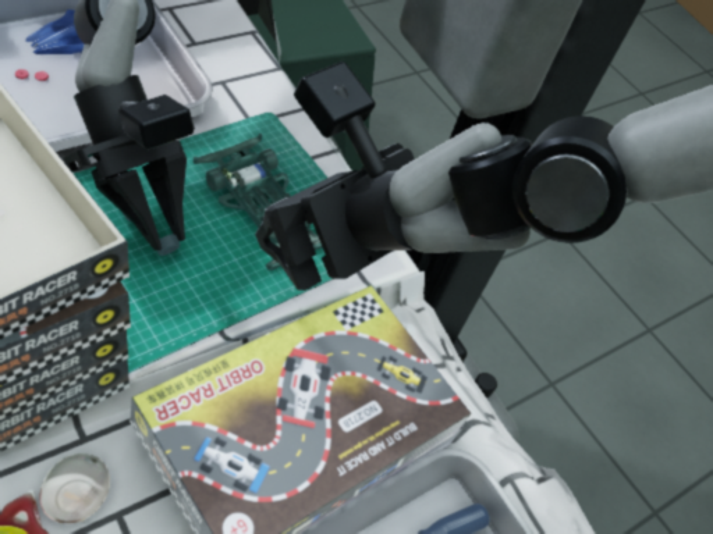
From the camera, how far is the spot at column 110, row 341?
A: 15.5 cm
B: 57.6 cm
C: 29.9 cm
B
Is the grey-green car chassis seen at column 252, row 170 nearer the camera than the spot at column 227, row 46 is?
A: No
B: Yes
B
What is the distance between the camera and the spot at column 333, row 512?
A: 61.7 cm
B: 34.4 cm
A
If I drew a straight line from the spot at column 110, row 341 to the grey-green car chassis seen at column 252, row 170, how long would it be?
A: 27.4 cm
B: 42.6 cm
A
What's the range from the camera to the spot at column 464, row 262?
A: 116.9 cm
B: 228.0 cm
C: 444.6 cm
A
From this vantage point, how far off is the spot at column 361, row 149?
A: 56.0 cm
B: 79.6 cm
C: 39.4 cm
A
